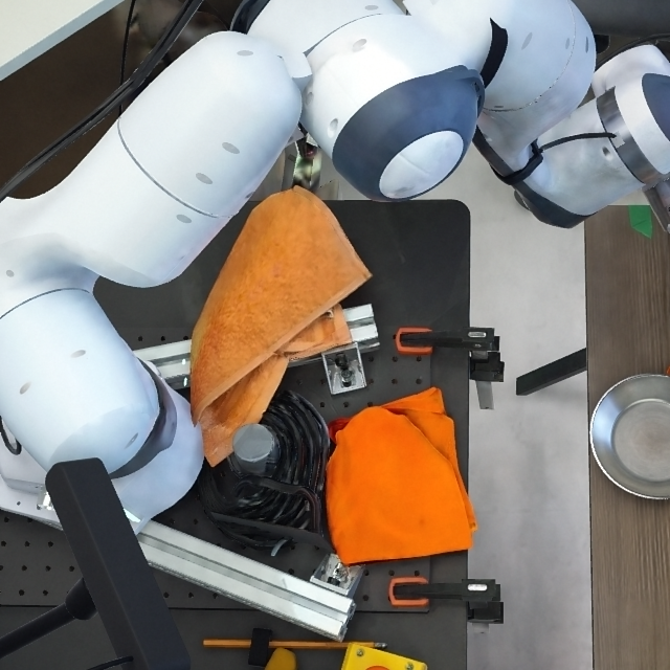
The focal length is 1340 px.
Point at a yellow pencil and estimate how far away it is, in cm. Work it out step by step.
Pixel: (303, 643)
Edge pixels: (269, 644), (387, 644)
Size in pixels = 387 - 269 = 118 px
True size: about 11.7 cm
Depth = focal length * true size / size in pixels = 1340 * 11.7 / 118 = 132.9 cm
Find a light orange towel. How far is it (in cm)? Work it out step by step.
Pixel: (254, 345)
Edge pixels: (190, 378), (346, 235)
Size in pixels = sqrt((346 - 190)^2 + (378 - 235)^2) = 212 px
True size: about 22.3 cm
Depth = focal length * true size / size in pixels = 1340 * 22.3 / 212 = 141.0 cm
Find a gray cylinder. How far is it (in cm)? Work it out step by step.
Pixel: (260, 456)
Edge pixels: (233, 450), (280, 450)
Size in pixels = 280 - 233 = 47 px
True size: about 4.9 cm
Depth = focal length * true size / size in pixels = 1340 * 4.9 / 47 = 139.7 cm
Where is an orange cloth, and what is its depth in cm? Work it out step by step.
Pixel: (419, 483)
Edge pixels: (374, 406), (409, 558)
Size in pixels = sqrt((409 - 374)^2 + (558 - 406)^2) = 156 px
True size: about 16.1 cm
Depth = focal length * true size / size in pixels = 1340 * 16.1 / 156 = 138.3 cm
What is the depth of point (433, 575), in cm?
135.0
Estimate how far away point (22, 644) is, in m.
1.004
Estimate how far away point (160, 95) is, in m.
0.934
